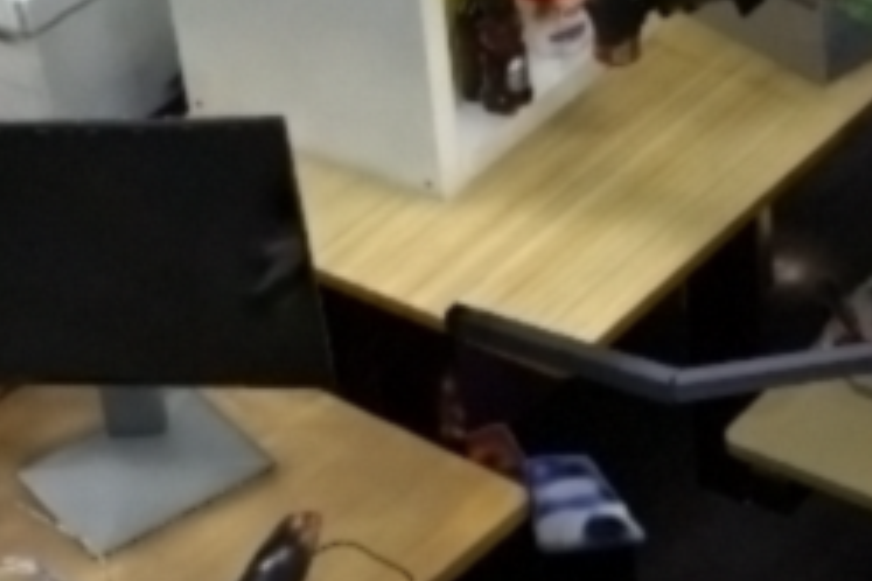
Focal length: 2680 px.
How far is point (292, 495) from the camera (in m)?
2.861
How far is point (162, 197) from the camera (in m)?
2.642
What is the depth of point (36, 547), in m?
2.864
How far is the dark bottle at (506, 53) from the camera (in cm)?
320.5
